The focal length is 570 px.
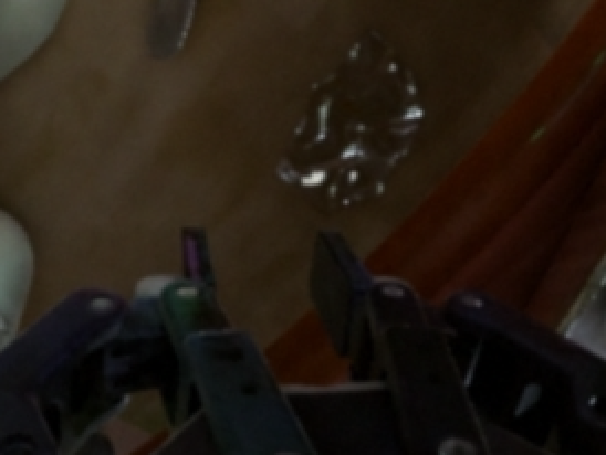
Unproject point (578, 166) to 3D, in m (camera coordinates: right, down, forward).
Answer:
(0.126, -0.023, 0.237)

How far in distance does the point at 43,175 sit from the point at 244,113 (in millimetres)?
141

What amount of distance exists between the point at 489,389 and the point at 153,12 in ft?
0.90

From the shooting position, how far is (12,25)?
28.9 cm

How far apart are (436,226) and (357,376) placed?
0.13m

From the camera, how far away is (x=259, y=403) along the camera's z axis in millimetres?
83

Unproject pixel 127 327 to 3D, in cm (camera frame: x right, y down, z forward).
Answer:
(-3.5, 2.1, 11.1)

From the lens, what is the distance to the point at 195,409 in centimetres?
9.9

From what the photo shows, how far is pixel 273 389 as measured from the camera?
8.7cm

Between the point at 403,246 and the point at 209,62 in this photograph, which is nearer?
the point at 403,246

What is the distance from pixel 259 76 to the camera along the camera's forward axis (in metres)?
0.35

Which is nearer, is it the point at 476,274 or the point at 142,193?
the point at 476,274

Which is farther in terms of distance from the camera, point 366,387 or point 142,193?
point 142,193

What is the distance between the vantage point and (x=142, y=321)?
0.12 m

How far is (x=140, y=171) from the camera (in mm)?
361

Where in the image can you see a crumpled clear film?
(370,115)

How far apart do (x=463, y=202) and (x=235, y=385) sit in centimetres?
18.7

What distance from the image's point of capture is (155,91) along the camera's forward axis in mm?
335
